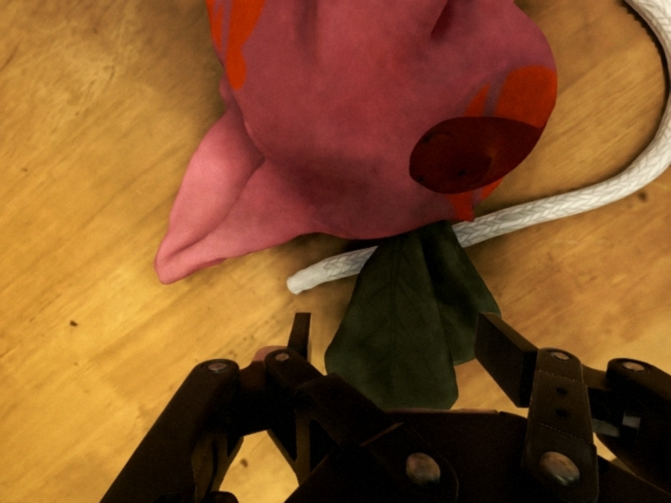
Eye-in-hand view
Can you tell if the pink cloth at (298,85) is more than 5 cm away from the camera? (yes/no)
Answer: yes
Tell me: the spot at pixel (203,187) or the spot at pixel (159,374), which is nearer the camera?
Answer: Closer: the spot at pixel (203,187)
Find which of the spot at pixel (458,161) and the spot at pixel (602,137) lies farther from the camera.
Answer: Looks like the spot at pixel (602,137).
